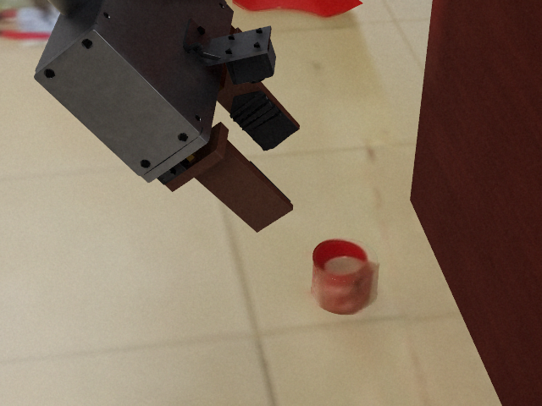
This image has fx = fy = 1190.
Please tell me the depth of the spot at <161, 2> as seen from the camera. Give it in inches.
25.2 inches.
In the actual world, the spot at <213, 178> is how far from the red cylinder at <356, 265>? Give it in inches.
39.1 inches.
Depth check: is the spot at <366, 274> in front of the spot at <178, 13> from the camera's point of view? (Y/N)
N.
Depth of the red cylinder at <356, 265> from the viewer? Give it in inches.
63.9 inches.
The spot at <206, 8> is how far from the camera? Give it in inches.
26.9 inches.
